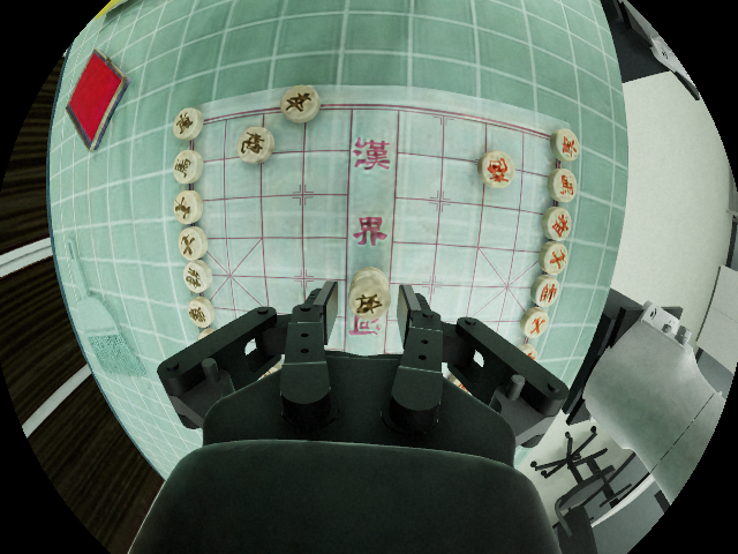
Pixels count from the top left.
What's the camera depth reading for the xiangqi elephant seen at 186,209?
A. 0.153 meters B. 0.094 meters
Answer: A.
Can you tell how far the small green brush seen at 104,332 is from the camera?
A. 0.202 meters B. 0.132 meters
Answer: A.
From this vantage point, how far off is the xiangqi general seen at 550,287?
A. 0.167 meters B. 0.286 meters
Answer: A.
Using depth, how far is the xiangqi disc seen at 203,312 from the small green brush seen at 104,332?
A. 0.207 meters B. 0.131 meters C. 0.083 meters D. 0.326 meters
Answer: A.
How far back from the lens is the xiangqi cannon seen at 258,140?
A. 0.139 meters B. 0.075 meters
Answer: A.
